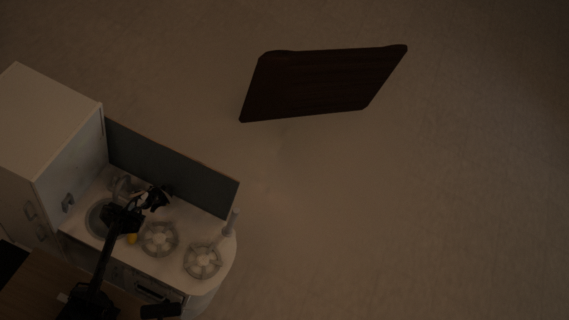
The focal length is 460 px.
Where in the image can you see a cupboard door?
[91,262]

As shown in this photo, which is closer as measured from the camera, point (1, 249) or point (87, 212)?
point (87, 212)

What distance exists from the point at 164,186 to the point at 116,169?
0.245 m

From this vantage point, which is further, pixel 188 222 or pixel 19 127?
pixel 188 222

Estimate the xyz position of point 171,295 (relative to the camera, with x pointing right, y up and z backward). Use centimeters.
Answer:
(-39.9, -47.8, -161.1)

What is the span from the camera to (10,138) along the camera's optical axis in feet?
4.076

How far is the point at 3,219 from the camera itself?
1.651 m

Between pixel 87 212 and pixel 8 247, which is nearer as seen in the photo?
pixel 87 212

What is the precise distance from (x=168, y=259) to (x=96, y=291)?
0.400 m

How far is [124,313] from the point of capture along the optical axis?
4.476 feet

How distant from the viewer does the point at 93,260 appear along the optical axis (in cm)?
170.9

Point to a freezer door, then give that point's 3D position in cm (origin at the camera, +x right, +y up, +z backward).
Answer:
[11,191], at (-80.4, -9.4, -134.4)

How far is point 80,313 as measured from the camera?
1213mm

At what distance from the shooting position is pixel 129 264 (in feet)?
4.991

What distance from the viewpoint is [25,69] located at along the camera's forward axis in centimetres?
135.8

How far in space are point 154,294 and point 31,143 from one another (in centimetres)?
75.7

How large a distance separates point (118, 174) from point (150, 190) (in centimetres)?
27.7

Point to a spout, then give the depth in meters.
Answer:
(118,188), 1.475 meters

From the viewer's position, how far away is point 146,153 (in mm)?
1511

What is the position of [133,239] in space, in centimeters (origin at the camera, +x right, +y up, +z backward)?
(-50.8, -26.7, -153.6)
